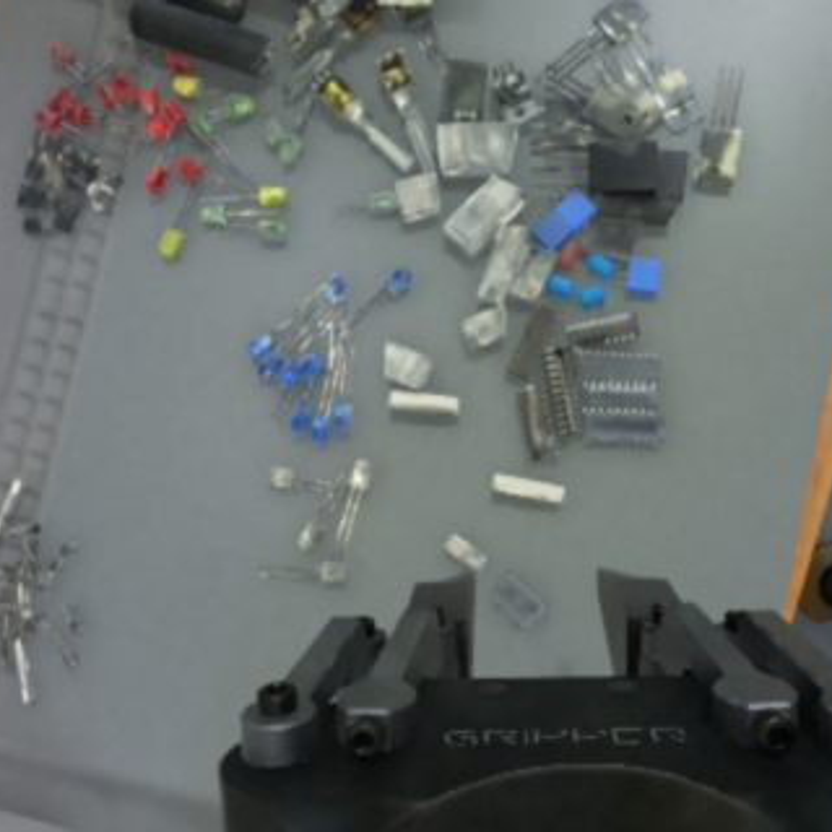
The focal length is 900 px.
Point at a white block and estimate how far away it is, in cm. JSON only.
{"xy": [508, 482], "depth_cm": 27.5}
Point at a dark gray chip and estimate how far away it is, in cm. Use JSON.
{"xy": [620, 401], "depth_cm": 27.8}
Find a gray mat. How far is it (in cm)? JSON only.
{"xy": [175, 510], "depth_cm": 29.0}
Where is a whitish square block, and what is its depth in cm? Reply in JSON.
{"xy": [422, 198], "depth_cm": 28.5}
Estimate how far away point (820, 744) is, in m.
0.119
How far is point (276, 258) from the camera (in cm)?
29.5
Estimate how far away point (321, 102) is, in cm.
29.8
